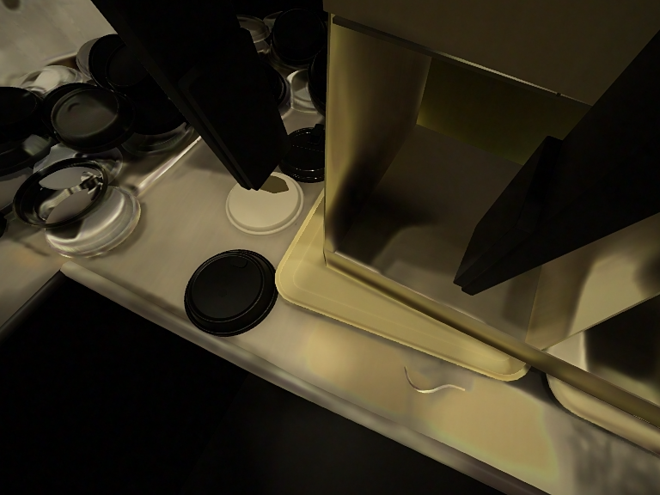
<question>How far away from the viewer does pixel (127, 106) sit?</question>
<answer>37.6 cm</answer>
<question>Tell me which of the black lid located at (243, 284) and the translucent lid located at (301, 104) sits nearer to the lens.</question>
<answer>the black lid</answer>
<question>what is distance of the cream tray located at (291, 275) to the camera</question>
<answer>29.2 cm</answer>
